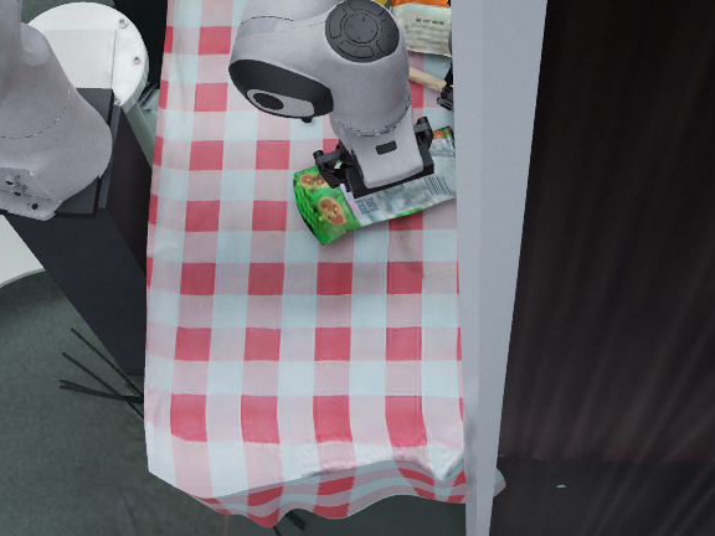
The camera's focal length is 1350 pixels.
[request] How far into the scene is pixel (x=109, y=214), counting from the camera (meters)? Format: JSON
[reply] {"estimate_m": 1.66}
[request] Is pixel (x=138, y=20) more in the foreground than pixel (x=358, y=375)? Format: JSON
[reply] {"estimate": false}
[request] Estimate how far from the lens pixel (x=396, y=328) is. (Unit: meters) Format: JSON
[reply] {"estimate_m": 1.56}
[request] Please determine how far apart pixel (x=396, y=328) and pixel (x=358, y=375) are. (Unit: meters) Format: JSON
[reply] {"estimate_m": 0.07}
[request] What's the range from the camera to pixel (x=184, y=57) (meters)? Format: JSON
[reply] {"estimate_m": 1.70}
